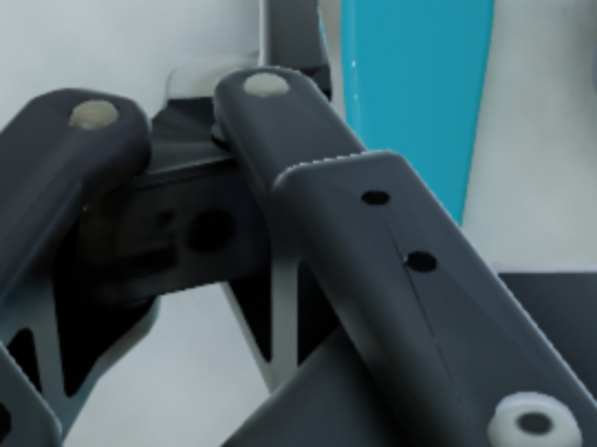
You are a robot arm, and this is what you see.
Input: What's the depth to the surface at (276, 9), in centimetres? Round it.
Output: I'd estimate 14 centimetres.
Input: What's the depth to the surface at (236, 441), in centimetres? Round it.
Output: I'd estimate 9 centimetres.
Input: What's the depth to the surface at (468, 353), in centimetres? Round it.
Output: I'd estimate 8 centimetres.
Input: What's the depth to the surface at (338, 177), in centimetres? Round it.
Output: I'd estimate 10 centimetres.
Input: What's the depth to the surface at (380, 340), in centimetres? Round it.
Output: I'd estimate 9 centimetres.
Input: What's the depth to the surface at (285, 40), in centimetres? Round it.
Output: I'd estimate 14 centimetres.
